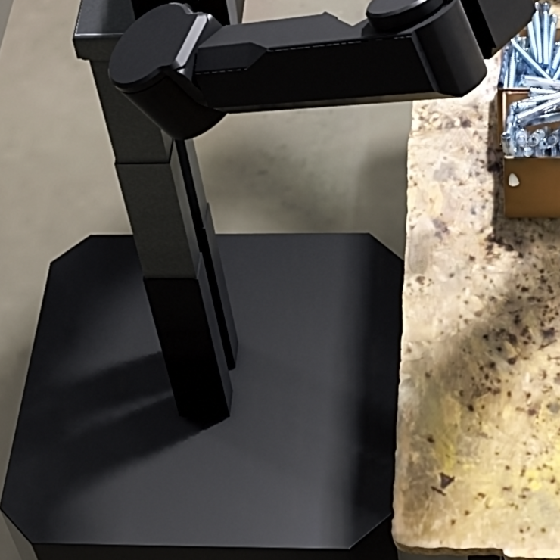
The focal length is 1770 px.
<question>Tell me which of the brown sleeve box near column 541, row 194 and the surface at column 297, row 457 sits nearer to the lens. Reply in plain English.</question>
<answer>The brown sleeve box near column 541, row 194 is closest.</answer>
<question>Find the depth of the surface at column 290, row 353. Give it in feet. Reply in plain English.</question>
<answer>Estimated at 9 feet.</answer>
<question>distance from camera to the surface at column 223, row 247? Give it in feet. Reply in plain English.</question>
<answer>10 feet.</answer>
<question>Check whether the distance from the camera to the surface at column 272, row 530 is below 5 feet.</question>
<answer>nope</answer>
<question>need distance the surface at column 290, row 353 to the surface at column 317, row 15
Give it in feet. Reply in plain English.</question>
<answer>The distance is about 4 feet.</answer>
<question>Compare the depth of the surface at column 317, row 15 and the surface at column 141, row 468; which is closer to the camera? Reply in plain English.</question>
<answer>The surface at column 317, row 15, by the look of it.</answer>
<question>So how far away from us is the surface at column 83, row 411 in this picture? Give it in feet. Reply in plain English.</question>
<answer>That's 9 feet.</answer>
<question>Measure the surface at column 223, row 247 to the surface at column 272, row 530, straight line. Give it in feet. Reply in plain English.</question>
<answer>The distance is about 2 feet.</answer>
